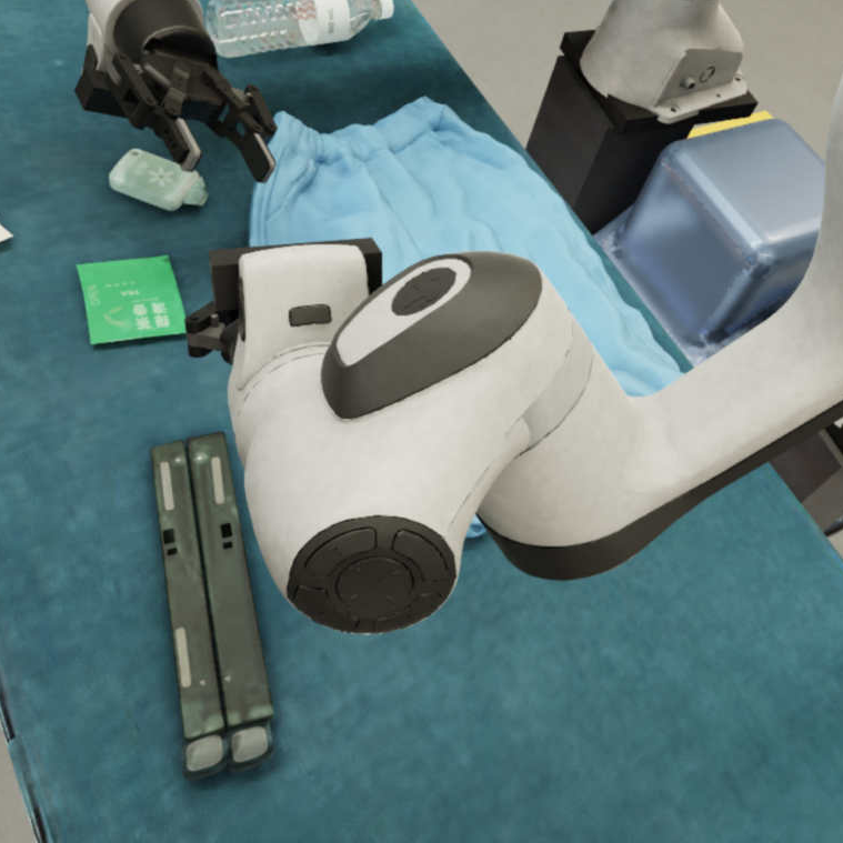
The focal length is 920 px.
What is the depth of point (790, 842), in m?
0.698
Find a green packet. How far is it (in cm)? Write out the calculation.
Location: (153, 305)
Opposite edges: (85, 304), (178, 293)
Span in pixels = √((178 - 85)² + (304 - 293)²) = 94 px
Actual span ≈ 8.3 cm
Distance from the camera = focal length × actual span / span in pixels = 920 × 8.3 / 94 = 81.2 cm
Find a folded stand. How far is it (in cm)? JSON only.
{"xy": [201, 744], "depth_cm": 64.9}
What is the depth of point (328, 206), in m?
0.955
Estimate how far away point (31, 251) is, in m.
0.870
